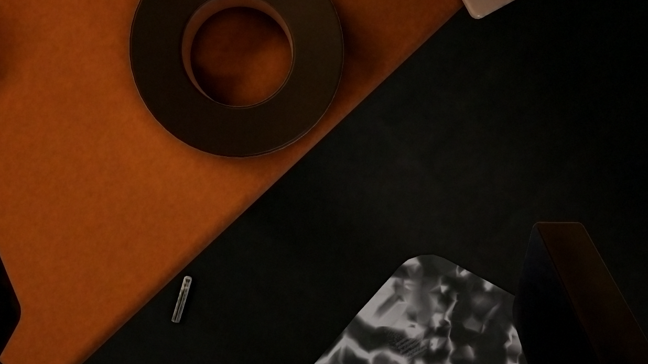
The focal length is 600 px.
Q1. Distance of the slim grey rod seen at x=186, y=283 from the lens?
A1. 0.755 meters.

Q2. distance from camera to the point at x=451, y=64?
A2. 0.768 meters.

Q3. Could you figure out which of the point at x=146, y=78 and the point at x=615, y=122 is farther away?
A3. The point at x=615, y=122.

